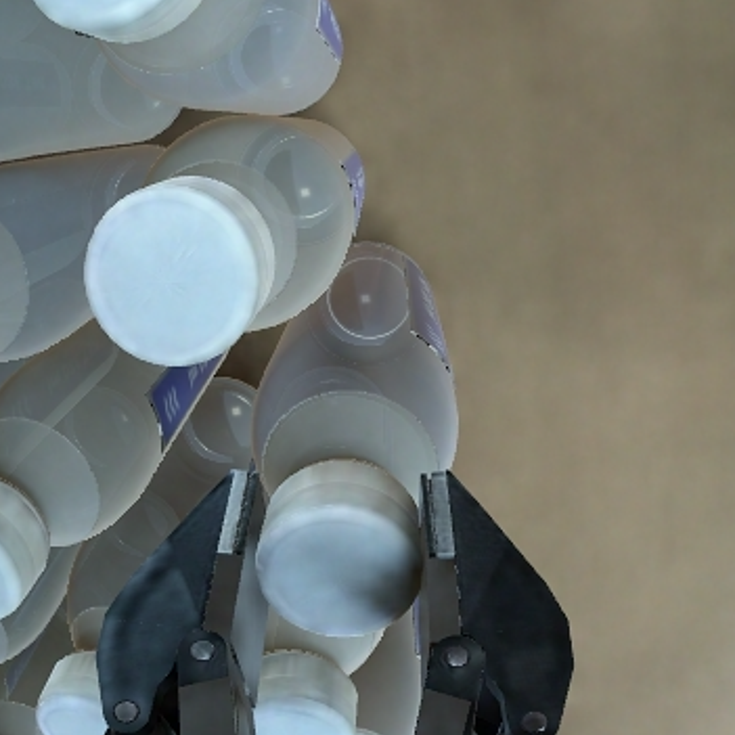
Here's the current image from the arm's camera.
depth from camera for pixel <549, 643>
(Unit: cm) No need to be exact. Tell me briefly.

The depth of pixel <549, 643> is 9 centimeters.

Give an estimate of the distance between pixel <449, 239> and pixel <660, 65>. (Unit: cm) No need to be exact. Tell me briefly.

From pixel <449, 239> to pixel <660, 65> it is 14 centimeters.

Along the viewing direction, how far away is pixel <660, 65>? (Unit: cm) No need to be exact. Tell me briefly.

In camera coordinates, pixel <660, 65> has a depth of 27 centimeters.

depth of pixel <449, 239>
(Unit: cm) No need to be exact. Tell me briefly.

Pixel <449, 239> is at a depth of 31 centimeters.

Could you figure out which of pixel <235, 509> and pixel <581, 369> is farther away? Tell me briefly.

Between pixel <235, 509> and pixel <581, 369>, the greater distance from the camera belongs to pixel <581, 369>.

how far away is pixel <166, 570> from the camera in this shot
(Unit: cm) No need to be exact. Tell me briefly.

Measured from the camera, pixel <166, 570> is 11 centimeters away.

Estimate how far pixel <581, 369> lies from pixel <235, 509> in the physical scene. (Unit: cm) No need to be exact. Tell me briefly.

The distance from pixel <235, 509> to pixel <581, 369> is 25 centimeters.

